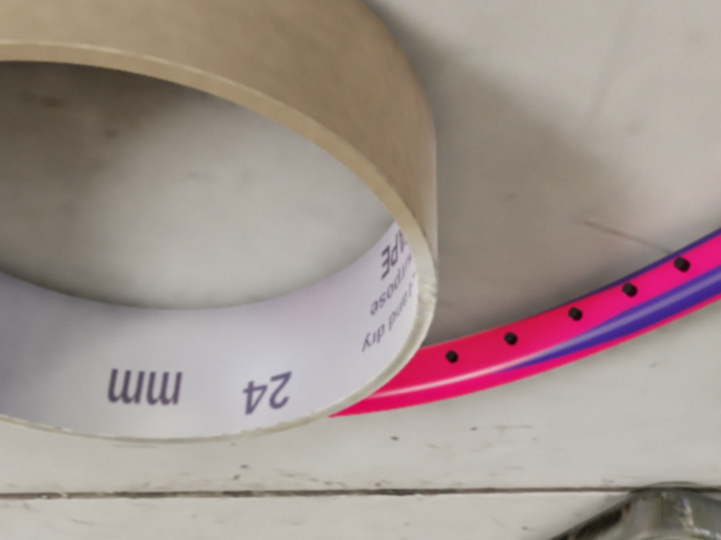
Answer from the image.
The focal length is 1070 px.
**Question:** Next: depth of pixel (110, 453) minus depth of pixel (678, 329).
**Answer:** It's 4.2 centimeters deeper.

**Question:** Report the depth value at pixel (620, 507).
**Answer:** I'd say 23.7 centimeters.

**Question:** Compute the norm of the vector from the masking tape roll at (257, 358) to pixel (620, 507).
**Answer:** Roughly 10.6 centimeters in a straight line.

**Question:** The masking tape roll at (257, 358) is how far from the camera?
**Answer:** 17.1 centimeters, roughly.

**Question:** Given pixel (109, 445) and pixel (260, 34), return the one farther from the camera.
**Answer:** It's pixel (109, 445).

**Question:** Depth estimate for pixel (430, 435), please.
**Answer:** Around 21.6 centimeters.

**Question:** Checking: how far is pixel (678, 329) from pixel (109, 445)?
**Answer:** 11.6 centimeters

**Question:** Checking: how far is pixel (260, 34) from pixel (110, 453)?
**Answer:** Around 13.7 centimeters, point to point.

